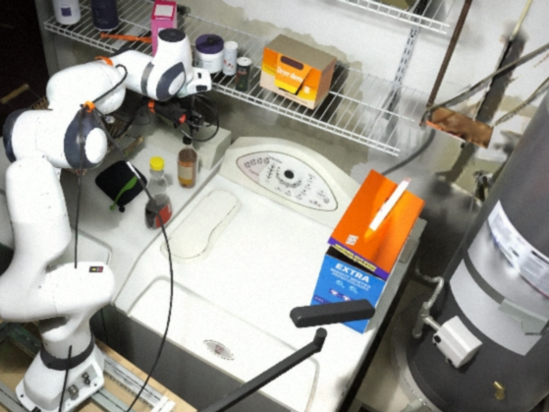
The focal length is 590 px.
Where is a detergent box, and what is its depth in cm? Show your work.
Position in the image: (380, 206)
Edge pixels: (335, 229), (398, 258)
Size in the image = √((398 − 335)² + (258 − 229)²) = 69 px
Actual size ≈ 17.0 cm
Depth = focal length × actual size / size in the image = 590 × 17.0 / 69 = 145.4 cm
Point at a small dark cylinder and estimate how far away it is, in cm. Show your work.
Position in the image: (243, 67)
Edge pixels: (241, 91), (244, 57)
Size in the image = √((244 − 241)² + (91 − 57)²) = 34 px
Actual size ≈ 9.8 cm
Depth = focal length × actual size / size in the image = 590 × 9.8 / 34 = 170.1 cm
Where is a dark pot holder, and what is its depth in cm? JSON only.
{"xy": [109, 180], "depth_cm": 190.1}
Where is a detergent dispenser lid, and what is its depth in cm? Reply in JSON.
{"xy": [200, 218], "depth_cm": 182.0}
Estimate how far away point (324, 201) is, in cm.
183.6
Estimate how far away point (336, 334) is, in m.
1.607
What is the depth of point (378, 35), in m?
1.798
